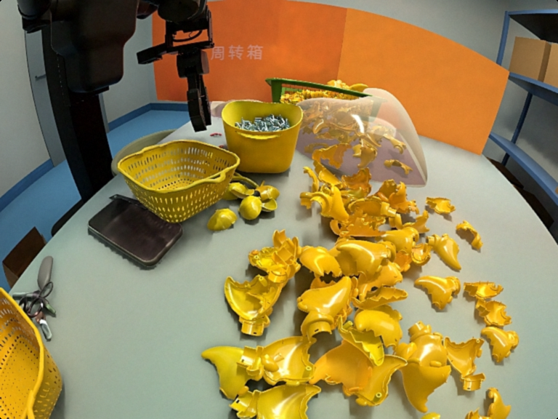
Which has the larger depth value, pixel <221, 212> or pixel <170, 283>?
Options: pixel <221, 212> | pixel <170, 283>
pixel <221, 212>
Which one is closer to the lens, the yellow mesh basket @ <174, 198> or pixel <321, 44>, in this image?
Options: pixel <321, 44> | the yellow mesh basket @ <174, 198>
the yellow mesh basket @ <174, 198>
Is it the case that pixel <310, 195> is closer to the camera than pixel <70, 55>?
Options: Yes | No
Yes
